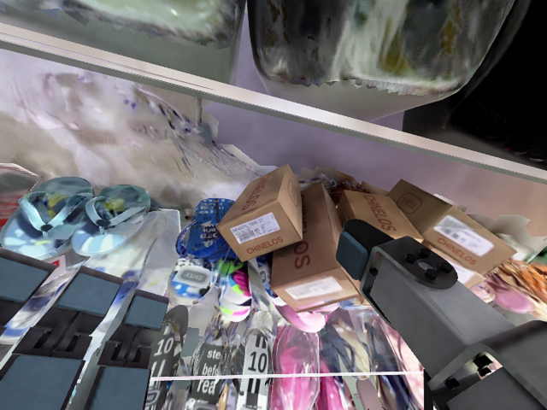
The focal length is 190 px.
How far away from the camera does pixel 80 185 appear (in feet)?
0.928

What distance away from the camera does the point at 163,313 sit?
0.425ft

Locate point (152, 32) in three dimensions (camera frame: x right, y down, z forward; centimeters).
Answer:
(-8.0, -11.4, 12.5)

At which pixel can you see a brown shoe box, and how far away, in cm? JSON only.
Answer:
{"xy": [257, 229], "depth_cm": 24.3}

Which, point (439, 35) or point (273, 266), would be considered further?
point (273, 266)

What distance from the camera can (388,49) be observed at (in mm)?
129

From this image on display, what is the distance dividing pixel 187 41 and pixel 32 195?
29.0 cm

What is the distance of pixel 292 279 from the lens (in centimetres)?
23.6

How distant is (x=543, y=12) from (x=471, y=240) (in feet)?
0.925

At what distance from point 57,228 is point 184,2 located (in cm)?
29.6

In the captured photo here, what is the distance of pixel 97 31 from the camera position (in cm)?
12.2

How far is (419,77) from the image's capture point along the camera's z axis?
0.138m

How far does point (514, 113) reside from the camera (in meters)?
0.150

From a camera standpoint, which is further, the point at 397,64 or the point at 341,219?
the point at 341,219

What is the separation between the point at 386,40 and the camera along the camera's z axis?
0.127 m

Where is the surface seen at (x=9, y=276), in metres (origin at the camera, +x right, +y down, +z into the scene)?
(-0.122, 0.033, 0.088)

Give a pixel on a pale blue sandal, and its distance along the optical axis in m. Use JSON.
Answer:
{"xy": [117, 208], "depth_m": 0.287}

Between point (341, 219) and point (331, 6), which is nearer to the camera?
point (331, 6)

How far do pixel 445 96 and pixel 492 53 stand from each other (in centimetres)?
3.7
